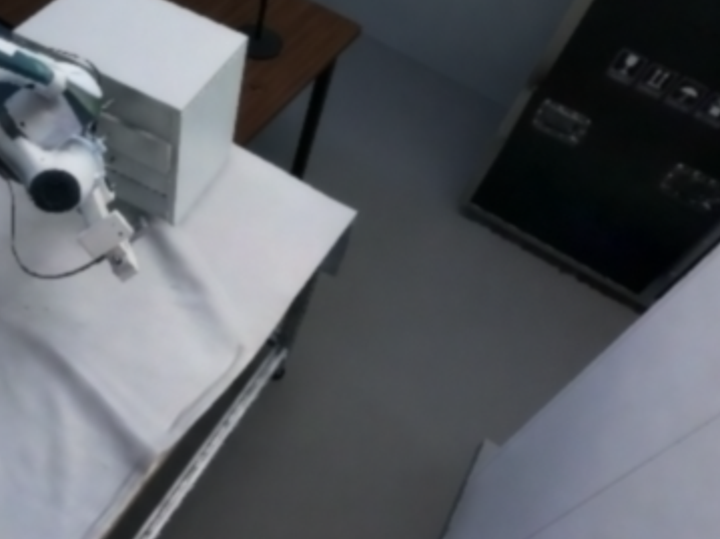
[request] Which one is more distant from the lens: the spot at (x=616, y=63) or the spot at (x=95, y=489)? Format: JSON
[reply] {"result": "spot at (x=616, y=63)"}
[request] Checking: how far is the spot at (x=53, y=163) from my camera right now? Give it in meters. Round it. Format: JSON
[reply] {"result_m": 0.9}
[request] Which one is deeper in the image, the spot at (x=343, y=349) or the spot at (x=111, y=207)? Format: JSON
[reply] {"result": "spot at (x=343, y=349)"}
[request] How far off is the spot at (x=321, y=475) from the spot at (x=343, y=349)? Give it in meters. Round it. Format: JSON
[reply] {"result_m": 0.4}
